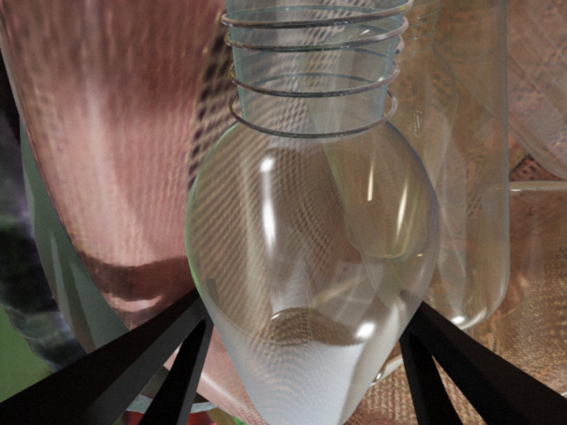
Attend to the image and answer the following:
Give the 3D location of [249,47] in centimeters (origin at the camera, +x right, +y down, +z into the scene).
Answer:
(-0.4, -2.1, 3.4)

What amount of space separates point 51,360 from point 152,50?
0.083 metres

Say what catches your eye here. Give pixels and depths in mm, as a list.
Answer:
- clear empty plastic bottle (283, 194): 41 mm

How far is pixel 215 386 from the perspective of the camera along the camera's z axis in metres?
0.134

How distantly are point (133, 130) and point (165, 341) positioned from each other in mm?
54

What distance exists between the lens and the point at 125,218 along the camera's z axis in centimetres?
6.2

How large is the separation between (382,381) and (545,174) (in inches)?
8.08

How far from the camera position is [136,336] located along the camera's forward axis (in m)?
0.068

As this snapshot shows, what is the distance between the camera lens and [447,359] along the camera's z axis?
2.77 inches

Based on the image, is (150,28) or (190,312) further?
(190,312)

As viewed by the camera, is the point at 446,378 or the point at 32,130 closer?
the point at 32,130

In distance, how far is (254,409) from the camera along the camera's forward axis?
153 millimetres

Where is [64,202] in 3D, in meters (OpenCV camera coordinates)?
(-0.042, -0.002, 0.052)

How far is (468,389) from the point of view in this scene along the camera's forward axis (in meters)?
0.062

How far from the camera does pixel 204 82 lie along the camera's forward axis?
0.199ft

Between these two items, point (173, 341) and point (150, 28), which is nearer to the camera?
point (150, 28)

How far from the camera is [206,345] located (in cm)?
10.0
